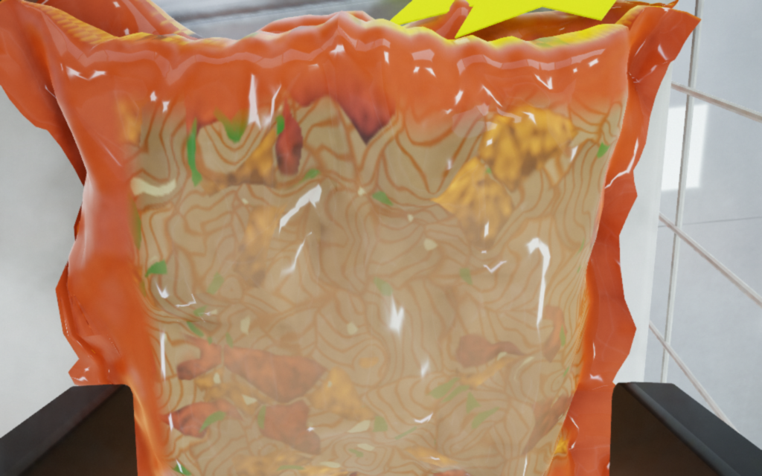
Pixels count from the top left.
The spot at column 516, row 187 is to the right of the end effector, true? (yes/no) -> yes
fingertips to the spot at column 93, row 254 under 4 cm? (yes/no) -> no
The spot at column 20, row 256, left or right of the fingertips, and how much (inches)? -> left: 5.0 in
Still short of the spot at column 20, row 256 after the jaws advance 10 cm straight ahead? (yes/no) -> yes
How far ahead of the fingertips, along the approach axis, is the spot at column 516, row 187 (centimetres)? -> 2.9 cm
